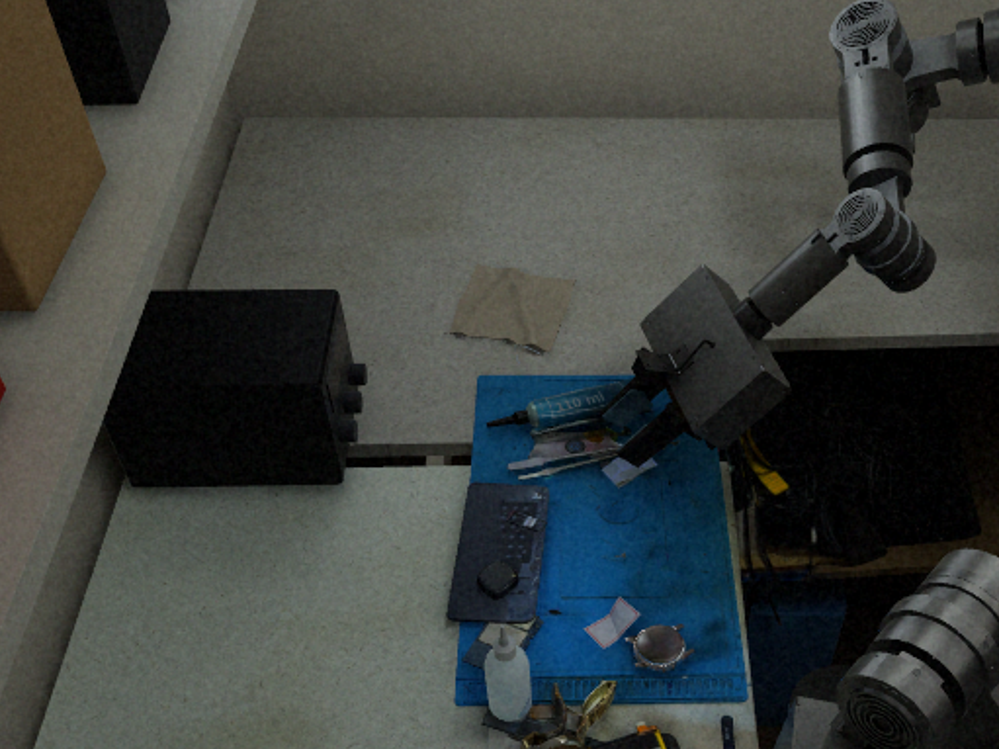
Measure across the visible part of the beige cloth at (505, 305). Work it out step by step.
Real size ≈ 12.0 cm
Opposite edges: (461, 297), (564, 316)
Size in pixels = sqrt((564 - 461)^2 + (316 - 297)^2) = 105 px
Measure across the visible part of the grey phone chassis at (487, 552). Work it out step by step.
Real size ≈ 7.7 cm
Opposite edges: (457, 548), (541, 559)
Size in pixels = sqrt((541 - 457)^2 + (559 - 548)^2) = 85 px
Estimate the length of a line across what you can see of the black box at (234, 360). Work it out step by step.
Real size ≈ 18.6 cm
Opposite edges: (234, 289), (234, 486)
Size in pixels = 486 - 289 = 197 px
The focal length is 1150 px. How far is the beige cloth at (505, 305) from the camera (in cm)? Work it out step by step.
Depth = focal length * real size / size in pixels = 1150 * 12.0 / 105 = 131.4 cm
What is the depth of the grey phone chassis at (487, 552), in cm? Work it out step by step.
Depth = focal length * real size / size in pixels = 1150 * 7.7 / 85 = 104.2 cm
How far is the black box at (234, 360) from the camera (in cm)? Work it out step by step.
Depth = focal length * real size / size in pixels = 1150 * 18.6 / 197 = 108.6 cm
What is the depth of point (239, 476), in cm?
108.5
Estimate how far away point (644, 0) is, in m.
1.46
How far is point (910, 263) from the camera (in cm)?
99.7
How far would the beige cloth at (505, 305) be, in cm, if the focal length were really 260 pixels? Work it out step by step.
Depth = focal length * real size / size in pixels = 260 * 12.0 / 105 = 29.7 cm
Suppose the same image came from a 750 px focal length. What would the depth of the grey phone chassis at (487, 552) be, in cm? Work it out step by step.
Depth = focal length * real size / size in pixels = 750 * 7.7 / 85 = 67.9 cm
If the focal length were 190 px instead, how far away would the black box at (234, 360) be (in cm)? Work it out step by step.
Depth = focal length * real size / size in pixels = 190 * 18.6 / 197 = 17.9 cm
